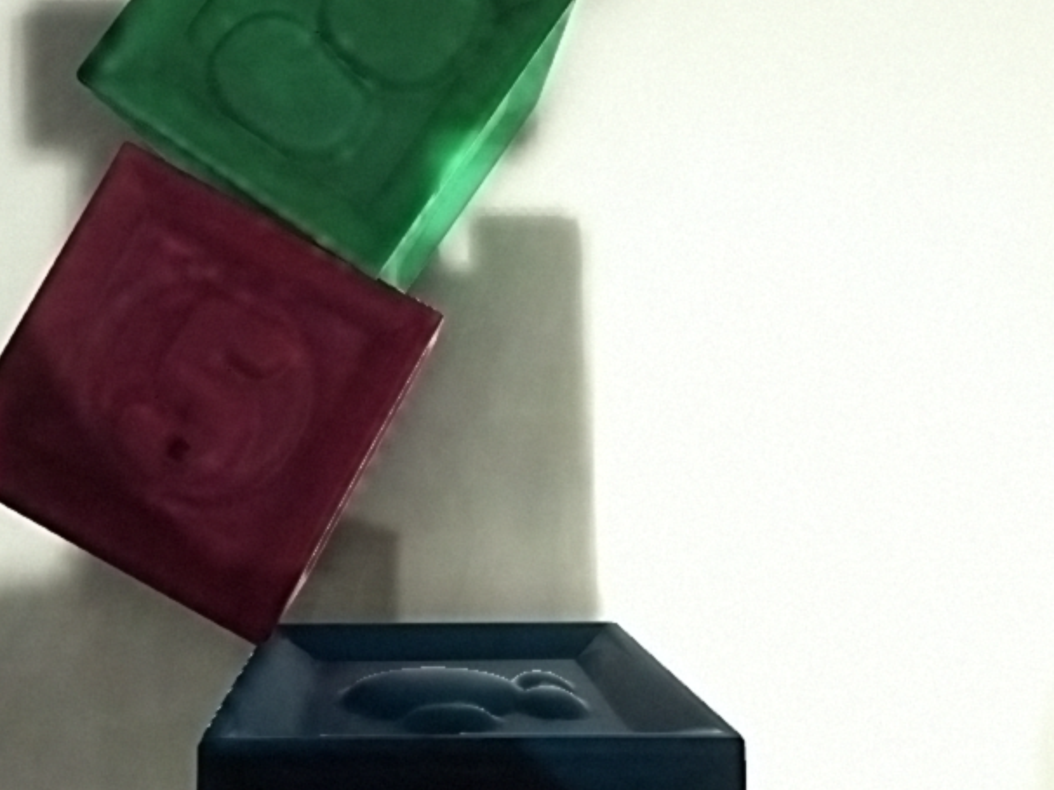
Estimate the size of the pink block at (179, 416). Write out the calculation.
Real size ≈ 5.4 cm
Edge pixels: (101, 558), (285, 226)
Size in pixels = √((285 − 101)² + (558 − 226)²) = 380 px
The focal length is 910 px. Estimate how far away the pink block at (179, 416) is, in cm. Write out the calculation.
Depth = focal length × real size / size in pixels = 910 × 5.4 / 380 = 12.9 cm
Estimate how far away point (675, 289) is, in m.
0.186
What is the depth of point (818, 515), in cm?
18.3
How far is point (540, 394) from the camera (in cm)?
18.5
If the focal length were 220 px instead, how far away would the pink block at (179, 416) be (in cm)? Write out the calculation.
Depth = focal length × real size / size in pixels = 220 × 5.4 / 380 = 3.1 cm
